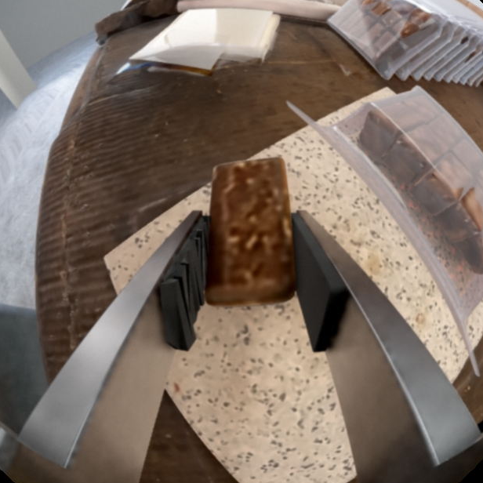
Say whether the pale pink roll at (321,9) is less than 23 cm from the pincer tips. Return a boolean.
False

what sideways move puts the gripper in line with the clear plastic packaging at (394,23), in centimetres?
18.7 to the right

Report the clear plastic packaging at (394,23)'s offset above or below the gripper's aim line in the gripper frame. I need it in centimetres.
21.8 up

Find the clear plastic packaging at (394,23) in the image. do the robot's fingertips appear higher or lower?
Lower

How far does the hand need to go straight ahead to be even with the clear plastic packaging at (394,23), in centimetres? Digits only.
16.8

